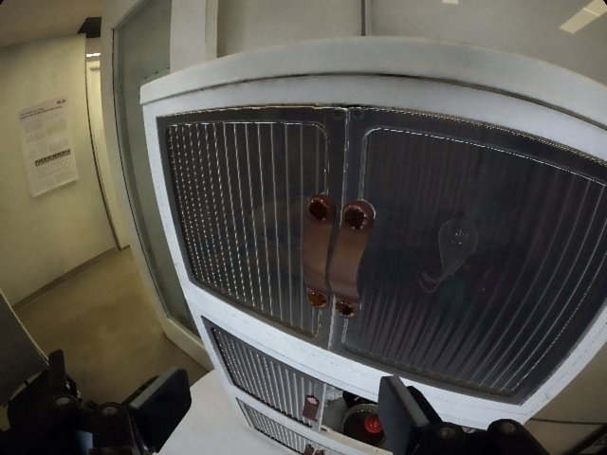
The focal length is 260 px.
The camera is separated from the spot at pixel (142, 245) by 123.7 centimetres.
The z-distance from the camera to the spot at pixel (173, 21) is 52.0 centimetres.
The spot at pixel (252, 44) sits 60.3 centimetres from the camera.
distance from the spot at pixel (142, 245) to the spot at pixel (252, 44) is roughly 115.5 centimetres
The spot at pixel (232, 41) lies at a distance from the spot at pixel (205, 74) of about 66.5 centimetres.
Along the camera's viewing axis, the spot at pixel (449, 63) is 9.0 centimetres out.
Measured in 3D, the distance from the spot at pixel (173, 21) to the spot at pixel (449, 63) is 81.4 centimetres.
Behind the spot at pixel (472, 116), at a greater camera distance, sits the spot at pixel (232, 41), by 53.0 centimetres.
